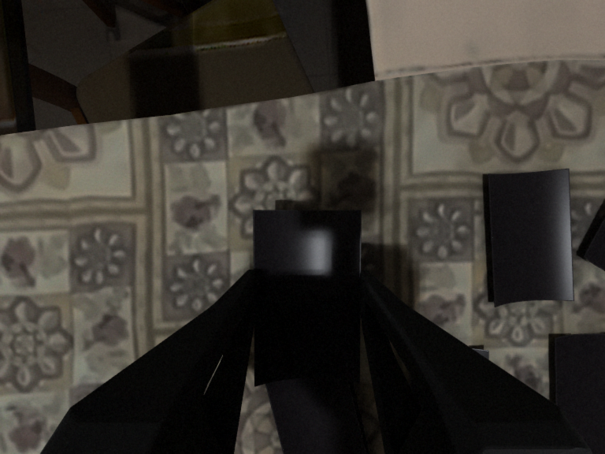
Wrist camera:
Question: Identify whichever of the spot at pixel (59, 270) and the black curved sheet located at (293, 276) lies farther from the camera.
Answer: The spot at pixel (59, 270).

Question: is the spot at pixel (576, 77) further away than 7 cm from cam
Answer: Yes.

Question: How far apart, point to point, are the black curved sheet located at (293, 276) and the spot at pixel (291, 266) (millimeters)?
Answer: 5 mm.

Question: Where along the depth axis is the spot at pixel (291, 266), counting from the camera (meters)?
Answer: 0.125 m.

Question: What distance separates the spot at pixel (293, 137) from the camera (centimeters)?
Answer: 16.5 cm.

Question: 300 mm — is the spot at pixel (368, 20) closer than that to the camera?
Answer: Yes.

